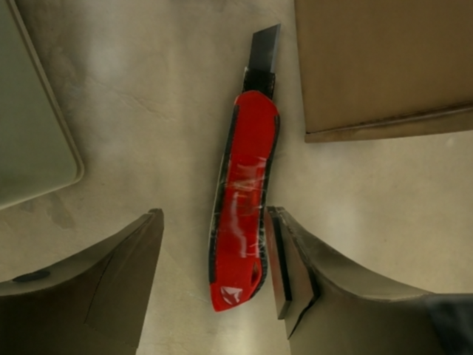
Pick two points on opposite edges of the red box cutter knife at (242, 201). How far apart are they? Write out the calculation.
Real size ≈ 18.1 cm
Edge pixels: (233, 307), (258, 31)
Size in pixels = √((258 - 233)² + (307 - 31)²) = 277 px
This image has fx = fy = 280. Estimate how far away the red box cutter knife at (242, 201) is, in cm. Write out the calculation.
Distance = focal length × real size / size in pixels = 280 × 18.1 / 277 = 18.3 cm
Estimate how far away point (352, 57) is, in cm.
11.5
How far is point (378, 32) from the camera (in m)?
0.096
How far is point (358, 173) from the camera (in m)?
0.196
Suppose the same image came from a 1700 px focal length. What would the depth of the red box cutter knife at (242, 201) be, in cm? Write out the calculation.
Distance = focal length × real size / size in pixels = 1700 × 18.1 / 277 = 111.1 cm
